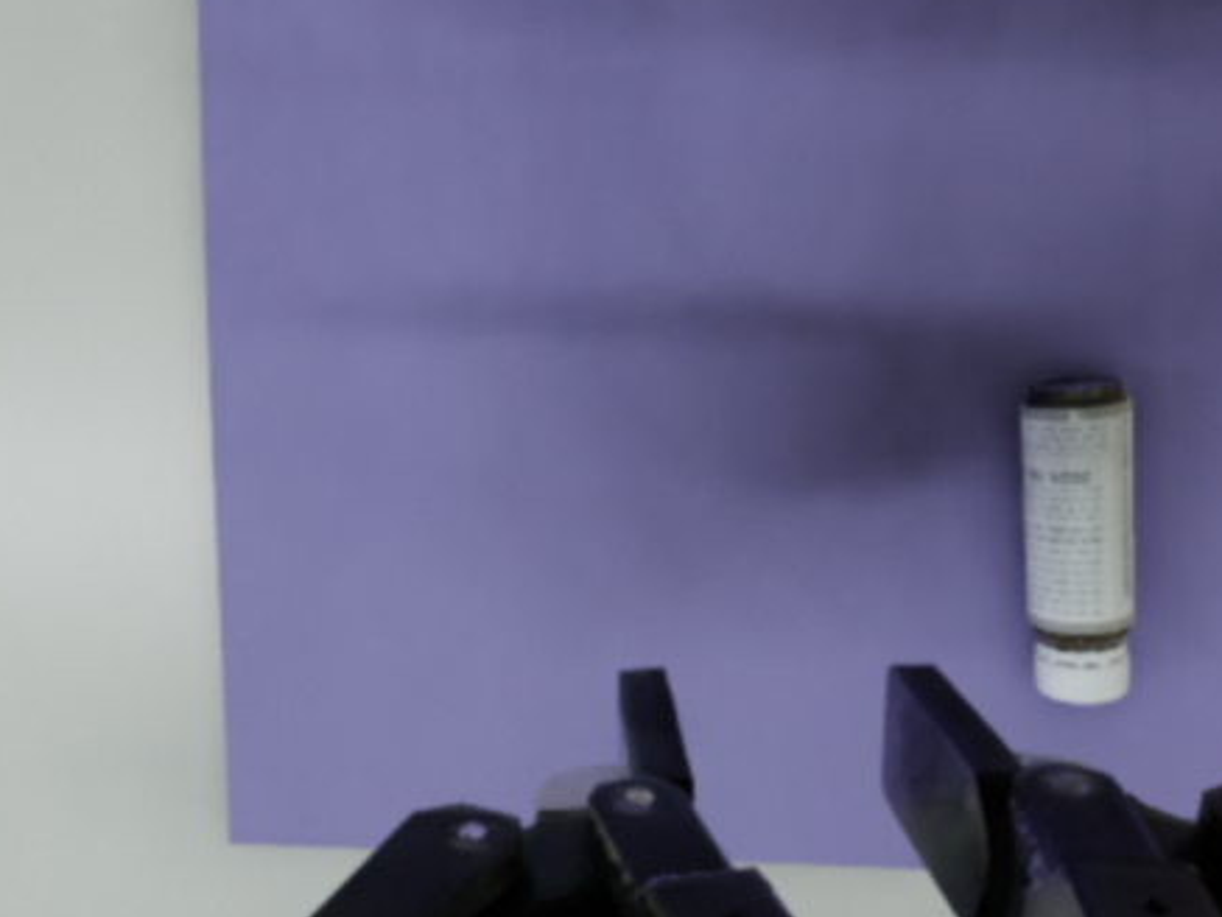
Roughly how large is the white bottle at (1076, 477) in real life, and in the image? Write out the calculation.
Actual size ~ 6.6 cm
Edges: (1076, 378), (1076, 651)
Size in pixels = 651 - 378 = 273 px
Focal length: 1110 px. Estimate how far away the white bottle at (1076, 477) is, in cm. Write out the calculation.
Distance = focal length * actual size / size in pixels = 1110 * 6.6 / 273 = 26.8 cm
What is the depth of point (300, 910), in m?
0.30
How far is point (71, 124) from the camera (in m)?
0.26
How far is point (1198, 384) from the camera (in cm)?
27.7
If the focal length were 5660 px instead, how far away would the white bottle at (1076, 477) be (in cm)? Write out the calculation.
Distance = focal length * actual size / size in pixels = 5660 * 6.6 / 273 = 136.8 cm
